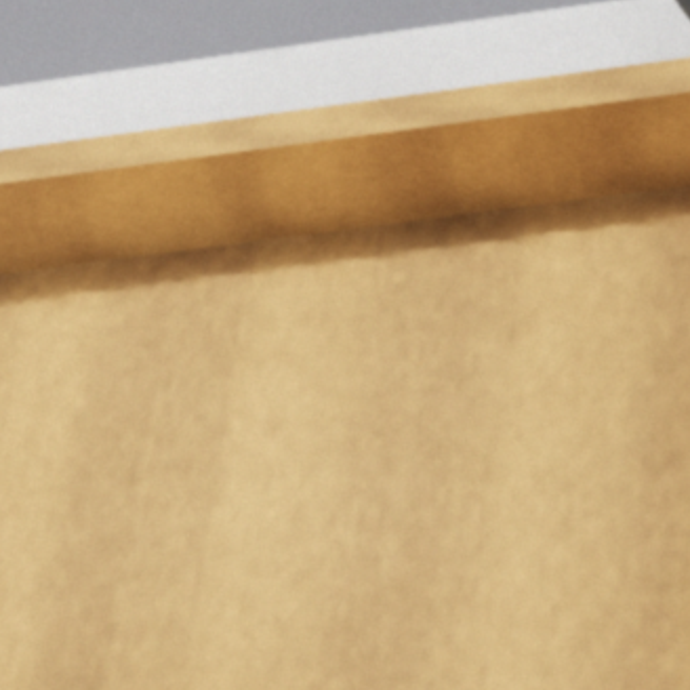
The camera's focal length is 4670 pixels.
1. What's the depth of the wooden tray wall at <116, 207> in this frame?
691 mm
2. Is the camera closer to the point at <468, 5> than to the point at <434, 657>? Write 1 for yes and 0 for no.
0
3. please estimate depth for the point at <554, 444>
644 mm
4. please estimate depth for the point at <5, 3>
2134 mm
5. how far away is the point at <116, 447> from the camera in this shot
666 mm
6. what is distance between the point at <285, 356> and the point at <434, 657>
70 mm
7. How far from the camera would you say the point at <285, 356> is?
672 mm
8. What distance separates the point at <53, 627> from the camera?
640 mm
